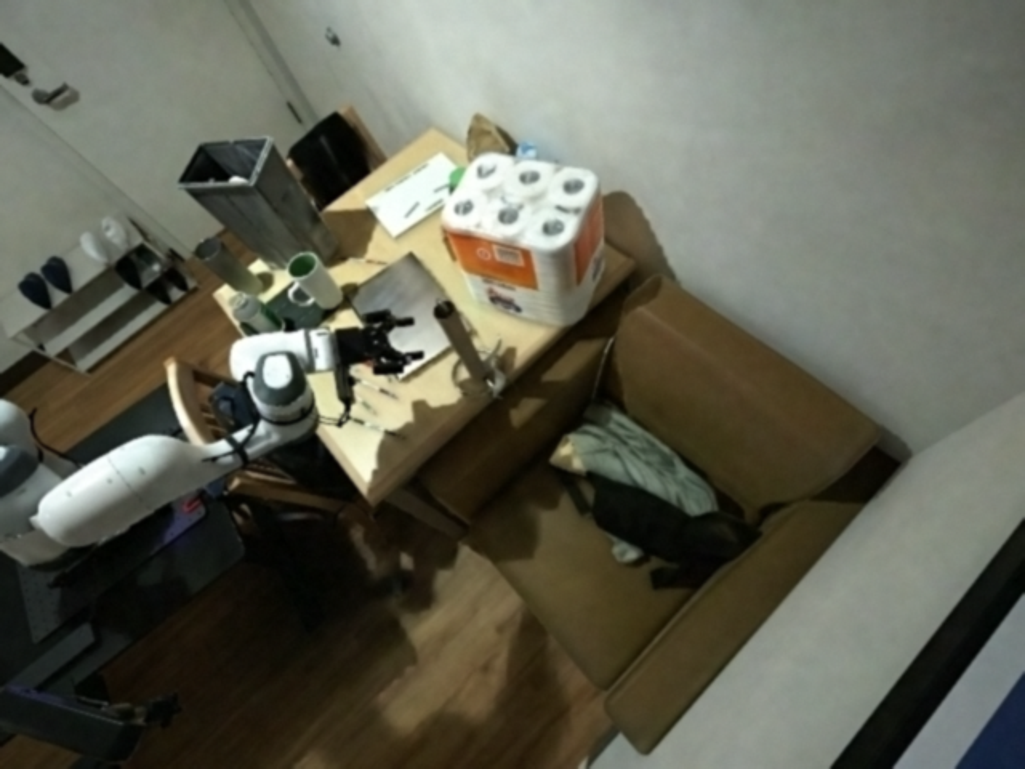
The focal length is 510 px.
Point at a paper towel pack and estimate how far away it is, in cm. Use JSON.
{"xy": [505, 244], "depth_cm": 106.1}
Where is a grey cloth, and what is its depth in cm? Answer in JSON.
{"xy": [617, 438], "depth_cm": 134.3}
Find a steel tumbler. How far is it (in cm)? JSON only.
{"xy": [209, 257], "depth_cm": 141.3}
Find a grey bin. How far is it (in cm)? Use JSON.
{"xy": [279, 237], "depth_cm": 138.5}
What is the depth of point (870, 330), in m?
0.894
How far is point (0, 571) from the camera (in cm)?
125.8
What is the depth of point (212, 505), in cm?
122.9
